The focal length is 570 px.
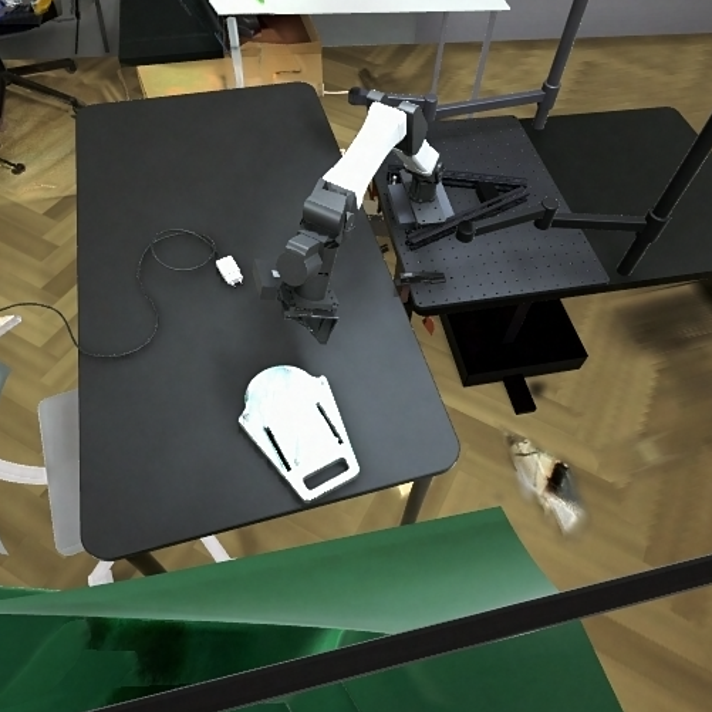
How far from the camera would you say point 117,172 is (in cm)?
148.8

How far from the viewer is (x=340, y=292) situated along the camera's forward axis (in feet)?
4.265

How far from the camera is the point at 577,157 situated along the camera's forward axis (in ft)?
5.212

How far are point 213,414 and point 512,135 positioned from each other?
3.760 ft

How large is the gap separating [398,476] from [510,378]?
106.2 cm

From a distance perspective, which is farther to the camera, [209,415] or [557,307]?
[557,307]

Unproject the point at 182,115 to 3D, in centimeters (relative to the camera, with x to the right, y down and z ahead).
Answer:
(-49.8, -69.0, 163.2)

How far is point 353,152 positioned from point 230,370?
50.6cm

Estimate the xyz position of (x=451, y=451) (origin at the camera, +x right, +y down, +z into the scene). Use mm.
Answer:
(182, 182, 1098)

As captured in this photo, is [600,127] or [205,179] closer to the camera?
[205,179]

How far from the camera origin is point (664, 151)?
1.618m

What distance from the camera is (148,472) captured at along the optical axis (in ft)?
3.457

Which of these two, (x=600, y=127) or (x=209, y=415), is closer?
(x=209, y=415)

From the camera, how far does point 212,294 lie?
4.204ft

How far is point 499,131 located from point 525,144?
8.5 centimetres

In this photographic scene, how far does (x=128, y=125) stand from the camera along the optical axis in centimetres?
159.7

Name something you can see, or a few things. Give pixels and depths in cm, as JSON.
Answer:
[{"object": "white plate", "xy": [294, 408], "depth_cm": 111.1}]

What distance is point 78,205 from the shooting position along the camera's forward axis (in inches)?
55.80
